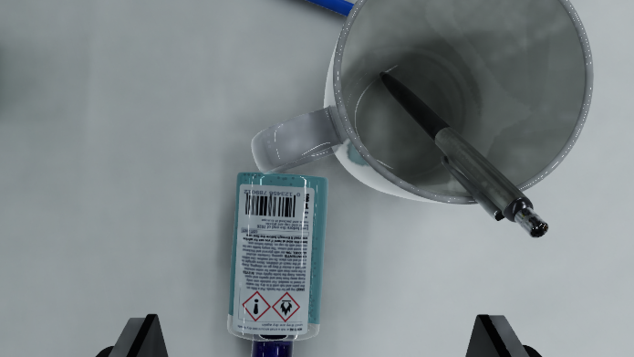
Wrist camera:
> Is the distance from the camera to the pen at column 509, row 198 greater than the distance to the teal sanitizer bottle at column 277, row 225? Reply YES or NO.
NO
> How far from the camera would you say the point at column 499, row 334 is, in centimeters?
roughly 9.7 cm
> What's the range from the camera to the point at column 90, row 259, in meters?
roughly 0.216 m
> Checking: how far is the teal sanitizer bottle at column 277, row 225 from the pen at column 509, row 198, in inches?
roughly 4.3 in
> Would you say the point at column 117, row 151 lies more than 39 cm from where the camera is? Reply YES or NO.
NO
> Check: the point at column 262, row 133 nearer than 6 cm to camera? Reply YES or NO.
NO
